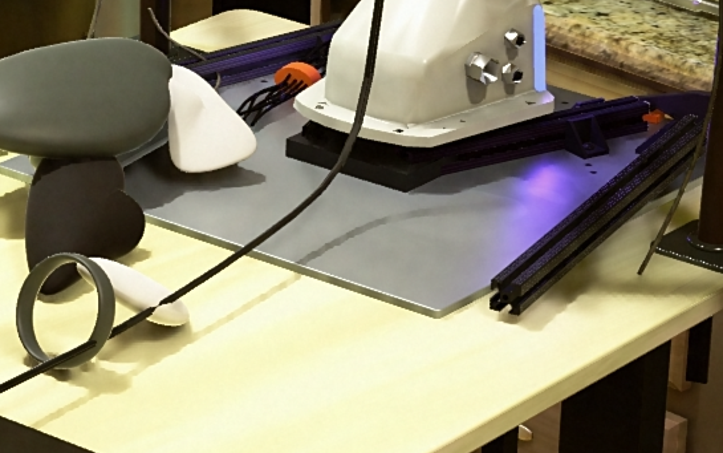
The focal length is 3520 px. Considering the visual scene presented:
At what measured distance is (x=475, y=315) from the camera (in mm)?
2586

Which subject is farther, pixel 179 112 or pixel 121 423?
pixel 179 112

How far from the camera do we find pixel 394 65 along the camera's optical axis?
2.791 metres

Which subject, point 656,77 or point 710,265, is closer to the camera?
point 710,265

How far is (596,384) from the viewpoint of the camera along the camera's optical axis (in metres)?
2.957

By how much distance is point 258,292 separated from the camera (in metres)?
2.609

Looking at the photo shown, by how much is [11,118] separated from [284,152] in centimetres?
27.2

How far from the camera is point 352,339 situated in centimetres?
253.7

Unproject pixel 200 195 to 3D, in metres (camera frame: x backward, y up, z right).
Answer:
(-2.764, 0.024, -0.126)

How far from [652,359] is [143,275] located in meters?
0.571

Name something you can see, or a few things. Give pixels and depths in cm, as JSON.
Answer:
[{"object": "dark grey ovoid", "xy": [135, 104], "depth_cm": 273.7}]

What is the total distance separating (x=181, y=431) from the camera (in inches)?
93.91

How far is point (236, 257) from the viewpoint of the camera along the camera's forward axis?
2580 millimetres

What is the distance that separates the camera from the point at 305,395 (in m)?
2.446

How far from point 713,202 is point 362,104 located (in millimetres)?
279

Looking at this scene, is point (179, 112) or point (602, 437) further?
point (602, 437)

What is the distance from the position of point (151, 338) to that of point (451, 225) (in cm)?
30.9

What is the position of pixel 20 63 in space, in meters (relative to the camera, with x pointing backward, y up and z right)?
(-2.734, 0.127, -0.265)
